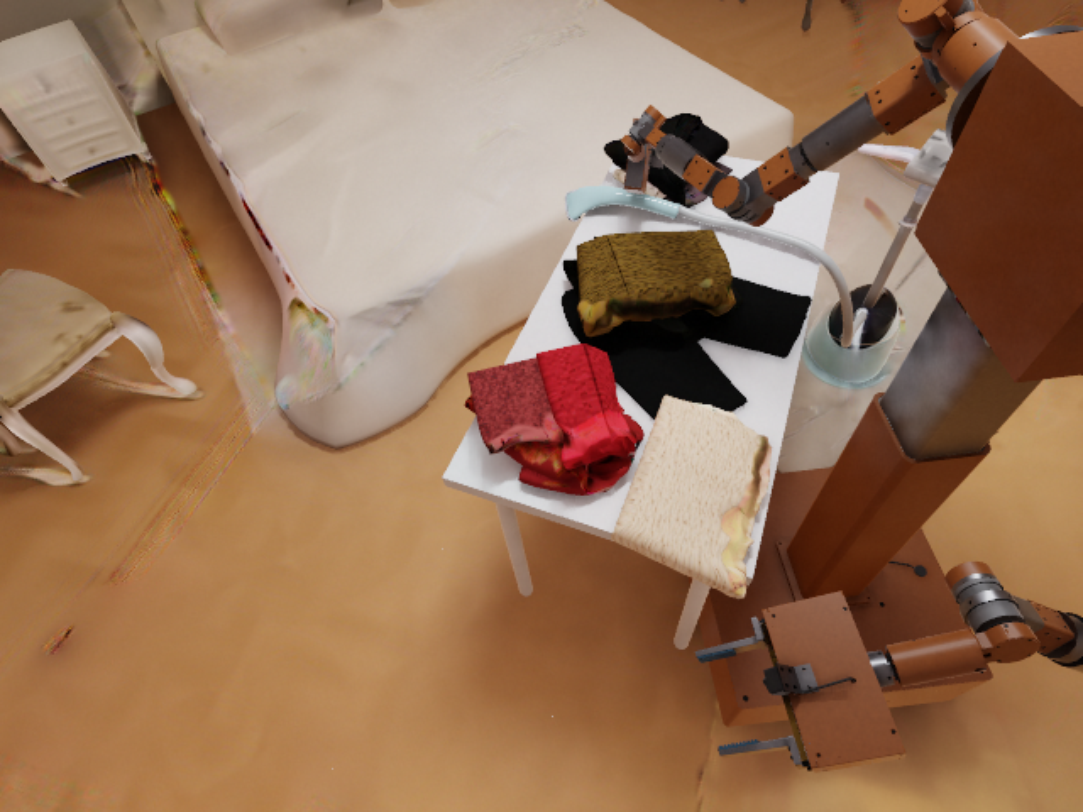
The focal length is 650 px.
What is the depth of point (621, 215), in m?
1.701
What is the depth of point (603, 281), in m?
1.372
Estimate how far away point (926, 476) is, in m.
1.053
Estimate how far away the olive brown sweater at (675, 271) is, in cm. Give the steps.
Real size ≈ 33.2 cm
Edge pixels: (579, 288), (729, 263)
Size in the image = √((729 − 579)² + (288 − 263)²) = 152 px
Depth = focal length × real size / size in the image = 650 × 33.2 / 152 = 142.0 cm
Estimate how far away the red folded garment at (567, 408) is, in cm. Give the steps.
Real size ≈ 27.3 cm
Edge pixels: (479, 428), (617, 397)
Size in the image = √((617 − 479)² + (428 − 397)²) = 141 px
Depth = focal length × real size / size in the image = 650 × 27.3 / 141 = 125.9 cm
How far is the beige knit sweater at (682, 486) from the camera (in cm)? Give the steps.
Real size ≈ 22.5 cm
Edge pixels: (636, 469), (756, 514)
Size in the image = √((756 − 636)² + (514 − 469)²) = 128 px
Depth = focal length × real size / size in the image = 650 × 22.5 / 128 = 114.3 cm
